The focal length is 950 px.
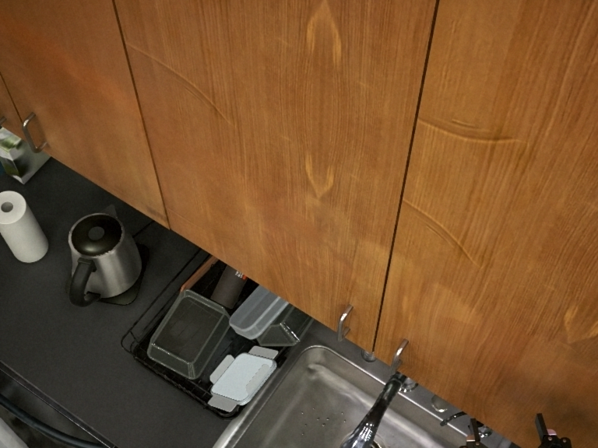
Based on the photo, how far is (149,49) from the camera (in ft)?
4.31

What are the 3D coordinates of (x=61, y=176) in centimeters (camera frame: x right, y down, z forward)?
(-61.6, -12.2, 247.9)

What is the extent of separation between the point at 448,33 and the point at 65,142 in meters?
1.05

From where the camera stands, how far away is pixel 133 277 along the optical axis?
2277mm

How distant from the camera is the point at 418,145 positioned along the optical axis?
1101mm

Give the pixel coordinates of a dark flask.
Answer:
[226, 288]

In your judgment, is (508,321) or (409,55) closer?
(409,55)

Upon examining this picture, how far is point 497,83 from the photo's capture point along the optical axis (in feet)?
3.07

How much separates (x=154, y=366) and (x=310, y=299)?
67.0 centimetres

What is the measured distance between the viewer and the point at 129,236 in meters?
2.18

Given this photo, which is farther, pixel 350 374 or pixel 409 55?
pixel 350 374

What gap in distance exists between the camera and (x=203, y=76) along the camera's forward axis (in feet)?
4.20

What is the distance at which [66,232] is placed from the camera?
240.0 cm

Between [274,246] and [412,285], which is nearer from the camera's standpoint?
[412,285]

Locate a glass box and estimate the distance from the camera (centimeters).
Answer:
(195, 314), 216.9 centimeters

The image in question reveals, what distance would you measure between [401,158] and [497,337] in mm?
359

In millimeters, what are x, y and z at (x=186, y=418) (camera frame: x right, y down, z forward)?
(-256, 443, 2167)

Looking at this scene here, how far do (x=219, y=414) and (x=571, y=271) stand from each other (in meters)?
1.11

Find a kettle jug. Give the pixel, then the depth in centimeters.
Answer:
(104, 248), 211.6 centimeters

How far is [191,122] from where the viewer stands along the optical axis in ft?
4.63
